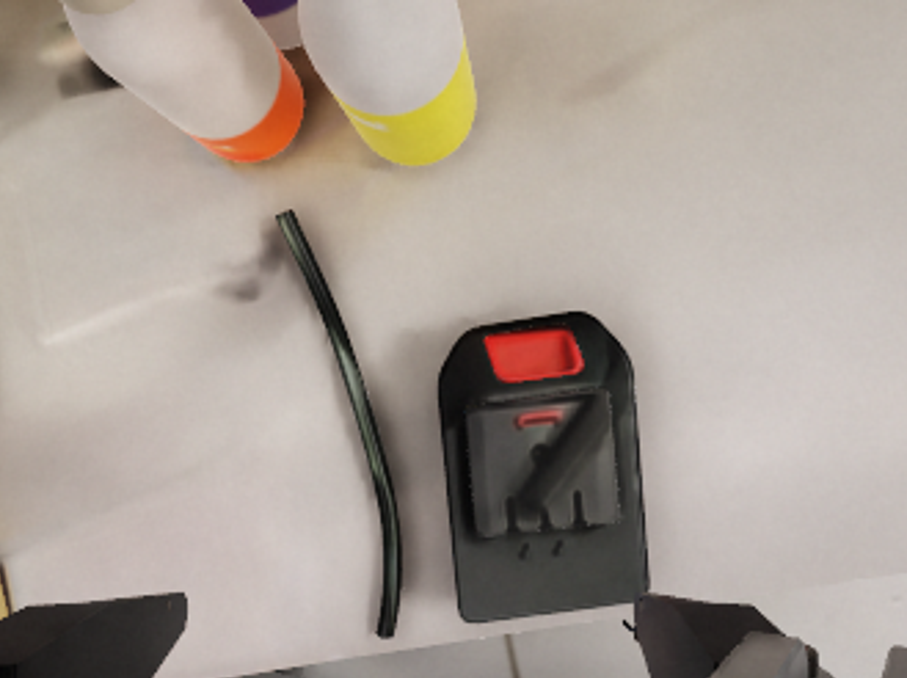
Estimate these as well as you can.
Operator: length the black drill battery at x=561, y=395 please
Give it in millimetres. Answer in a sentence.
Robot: It's about 109 millimeters long.
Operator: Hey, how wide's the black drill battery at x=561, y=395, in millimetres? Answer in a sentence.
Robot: That'd be about 71 millimeters.
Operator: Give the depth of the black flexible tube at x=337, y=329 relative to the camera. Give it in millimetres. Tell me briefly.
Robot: 334 millimeters from the camera.
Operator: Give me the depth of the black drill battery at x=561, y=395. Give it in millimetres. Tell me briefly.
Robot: Somewhere near 295 millimeters.
